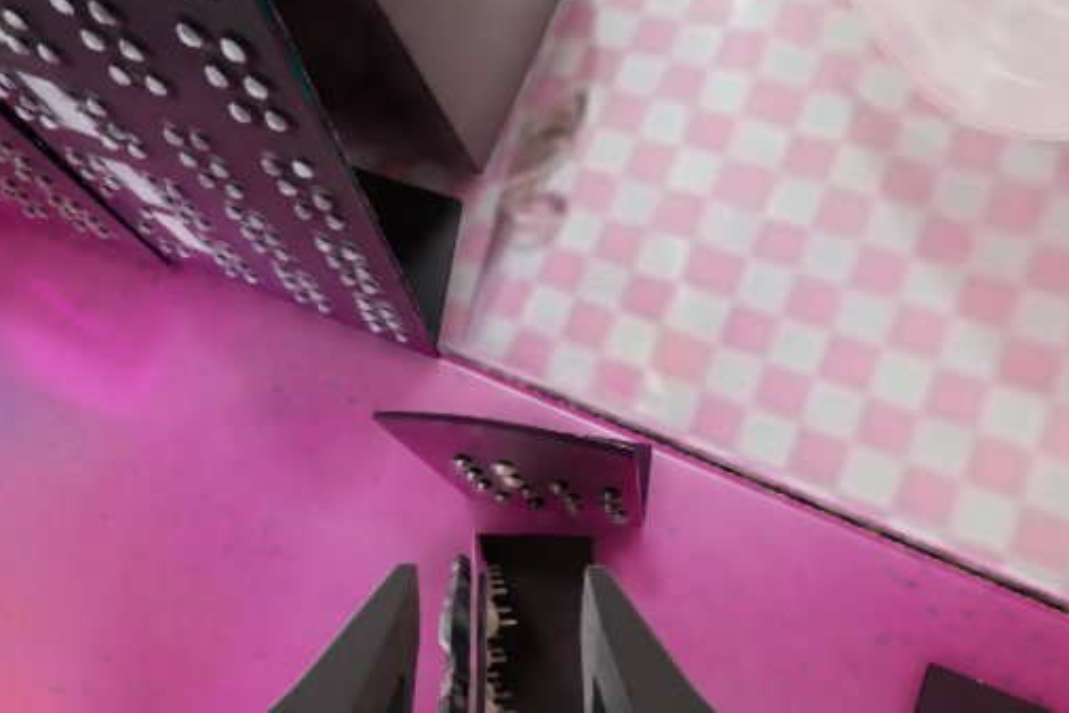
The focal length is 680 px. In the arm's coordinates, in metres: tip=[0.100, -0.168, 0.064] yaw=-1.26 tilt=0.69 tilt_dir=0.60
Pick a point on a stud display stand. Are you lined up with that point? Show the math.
Stud display stand: at (521, 473)
Where the gripper would land if lowered straight down: (583, 542)
Gap right in the picture ≈ -0.009 m
Gap up in the picture ≈ 0.019 m
Picture right, in the arm's axes = (cos(yaw), sin(yaw)) = (cos(-1.26), sin(-1.26)) = (0.306, -0.952)
Picture up, in the arm's axes = (-sin(yaw), cos(yaw)) = (0.952, 0.306)
Move = gap right × picture right + gap up × picture up = -0.009 × (0.306, -0.952) + 0.019 × (0.952, 0.306) = (0.015, 0.014) m
Goal = tip + move = (0.100, -0.168) + (0.015, 0.014) = (0.115, -0.154) m
Distance to move = √(0.015² + 0.014²) = 0.021 m
Lined up (within 0.02 m)? 0.021 ≥ 0.02, so no
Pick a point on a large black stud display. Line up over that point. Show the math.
Large black stud display: at (112, 41)
Where the gripper would land if lowered straight down: (583, 542)
Gap right in the picture ≈ -0.076 m
Gap up in the picture ≈ 0.099 m
Picture right, in the arm's axes = (cos(yaw), sin(yaw)) = (cos(-1.26), sin(-1.26)) = (0.306, -0.952)
Picture up, in the arm's axes = (-sin(yaw), cos(yaw)) = (0.952, 0.306)
Move = gap right × picture right + gap up × picture up = -0.076 × (0.306, -0.952) + 0.099 × (0.952, 0.306) = (0.071, 0.103) m
Goal = tip + move = (0.100, -0.168) + (0.071, 0.103) = (0.171, -0.065) m
Distance to move = √(0.071² + 0.103²) = 0.125 m
Already lined up (within 0.02 m)? 0.125 ≥ 0.02, so no
